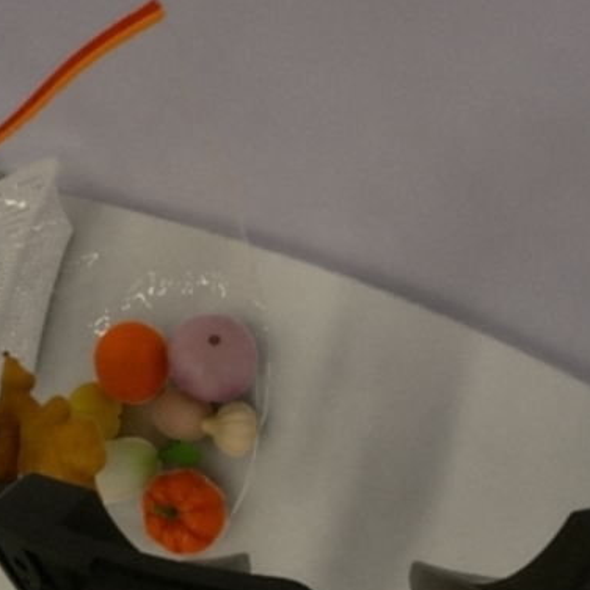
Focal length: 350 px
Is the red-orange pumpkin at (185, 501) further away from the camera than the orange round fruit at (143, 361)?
No
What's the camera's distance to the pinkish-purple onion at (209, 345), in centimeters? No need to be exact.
About 28 centimeters
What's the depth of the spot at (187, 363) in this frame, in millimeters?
About 271 millimeters
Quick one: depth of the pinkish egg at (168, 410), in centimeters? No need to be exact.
About 27 centimeters
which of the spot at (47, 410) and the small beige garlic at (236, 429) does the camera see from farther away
The small beige garlic at (236, 429)
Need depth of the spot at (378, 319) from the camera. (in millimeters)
About 338 millimeters
